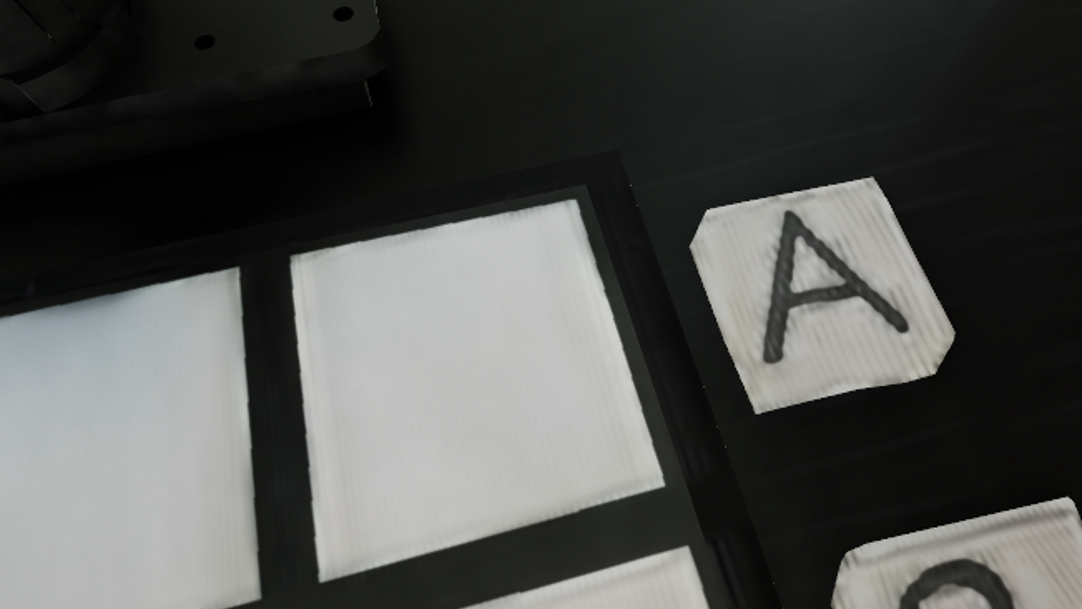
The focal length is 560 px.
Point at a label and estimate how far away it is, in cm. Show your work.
Position in the image: (765, 275)
Opposite edges: (715, 315), (922, 271)
Span in pixels = sqrt((922 - 715)^2 + (315 - 271)^2) = 212 px
True span: about 6.0 cm
Distance = focal length * true span / span in pixels = 560 * 6.0 / 212 = 15.8 cm
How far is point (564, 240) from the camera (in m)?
0.161
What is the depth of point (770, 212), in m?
0.161
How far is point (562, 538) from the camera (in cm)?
13.2
